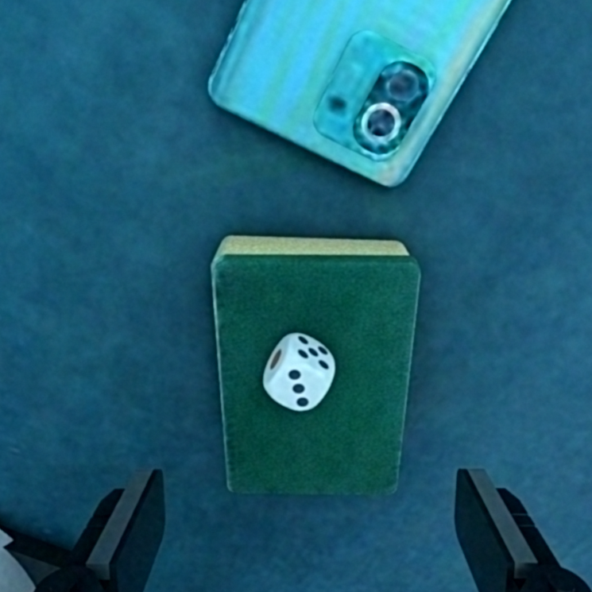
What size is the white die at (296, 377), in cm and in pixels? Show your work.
Actual size ≈ 2.3 cm
Edge pixels: (283, 405), (315, 340)
Size in the image = √((315 - 283)² + (405 - 340)²) = 72 px
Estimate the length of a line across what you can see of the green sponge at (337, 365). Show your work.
Actual size ≈ 6.6 cm
Edge pixels: (218, 364), (409, 366)
Size in the image = √((409 - 218)² + (366 - 364)²) = 191 px
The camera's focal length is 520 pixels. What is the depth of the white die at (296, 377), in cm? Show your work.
Depth = focal length × actual size / size in the image = 520 × 2.3 / 72 = 16.6 cm
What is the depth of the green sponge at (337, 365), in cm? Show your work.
Depth = focal length × actual size / size in the image = 520 × 6.6 / 191 = 18.0 cm
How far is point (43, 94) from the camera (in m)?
0.170
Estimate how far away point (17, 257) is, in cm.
19.3
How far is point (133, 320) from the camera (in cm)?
20.4
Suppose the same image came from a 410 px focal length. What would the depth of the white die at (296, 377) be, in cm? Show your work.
Depth = focal length × actual size / size in the image = 410 × 2.3 / 72 = 13.1 cm
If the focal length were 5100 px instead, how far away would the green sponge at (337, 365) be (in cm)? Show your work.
Depth = focal length × actual size / size in the image = 5100 × 6.6 / 191 = 176.2 cm
